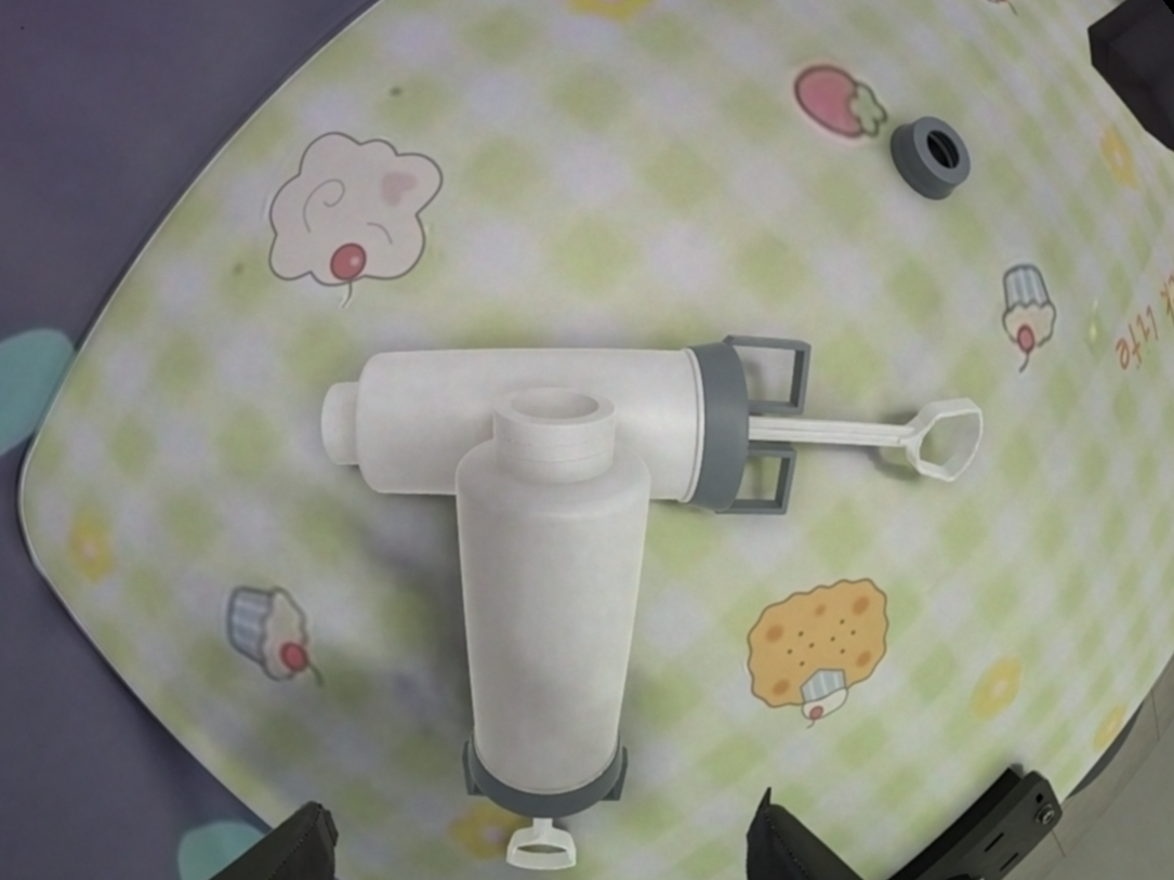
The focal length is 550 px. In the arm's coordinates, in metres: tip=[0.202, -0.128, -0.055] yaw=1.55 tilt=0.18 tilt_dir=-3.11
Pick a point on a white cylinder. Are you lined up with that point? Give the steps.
White cylinder: at (563, 478)
Going straight down, the gripper lands at: (548, 715)
Error right in the image ≈ 0.003 m
Error up in the image ≈ 0.060 m
Image right, in the arm's axes = (cos(yaw), sin(yaw)) = (cos(1.55), sin(1.55)) = (0.021, 1.000)
Image up, in the arm's axes = (-sin(yaw), cos(yaw)) = (-1.000, 0.021)
Move = error right * image right + error up * image up = 0.003 * (0.021, 1.000) + 0.060 * (-1.000, 0.021) = (-0.060, 0.004) m
New position = tip + move = (0.202, -0.128) + (-0.060, 0.004) = (0.142, -0.124) m
Distance to move = sqrt((-0.060)^2 + 0.004^2) = 0.060 m
Lined up (within 0.02 m)? 0.060 >= 0.02, so no
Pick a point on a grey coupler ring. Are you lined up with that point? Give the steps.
Grey coupler ring: at (912, 156)
Going straight down, the gripper lands at: (548, 715)
Error right in the image ≈ 0.140 m
Error up in the image ≈ 0.183 m
Image right, in the arm's axes = (cos(yaw), sin(yaw)) = (cos(1.55), sin(1.55)) = (0.021, 1.000)
Image up, in the arm's axes = (-sin(yaw), cos(yaw)) = (-1.000, 0.021)
Move = error right * image right + error up * image up = 0.140 * (0.021, 1.000) + 0.183 * (-1.000, 0.021) = (-0.180, 0.144) m
New position = tip + move = (0.202, -0.128) + (-0.180, 0.144) = (0.022, 0.016) m
Distance to move = sqrt((-0.180)^2 + 0.144^2) = 0.231 m
Lined up (within 0.02 m)? 0.231 >= 0.02, so no
